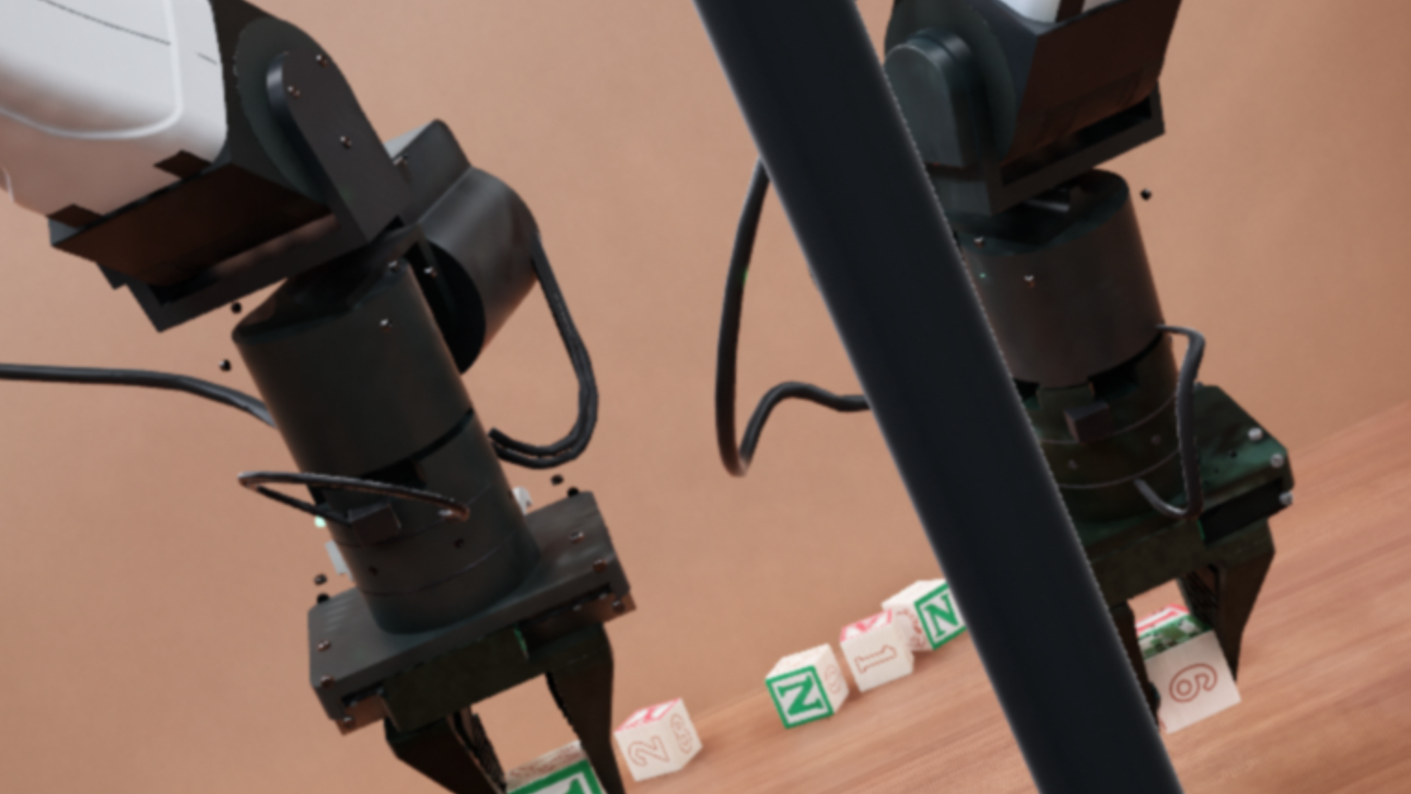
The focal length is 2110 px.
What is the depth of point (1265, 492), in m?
0.711
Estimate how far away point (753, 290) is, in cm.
117.7
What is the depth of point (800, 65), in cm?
33.8
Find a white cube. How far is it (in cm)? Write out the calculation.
Position in the image: (1204, 670)
Edge pixels: (1153, 684), (1223, 656)
Size in the image = sqrt((1223 - 1153)^2 + (684 - 656)^2) = 75 px
True size: about 2.8 cm
Distance from the camera = focal length * true size / size in the image = 2110 * 2.8 / 75 = 78.8 cm
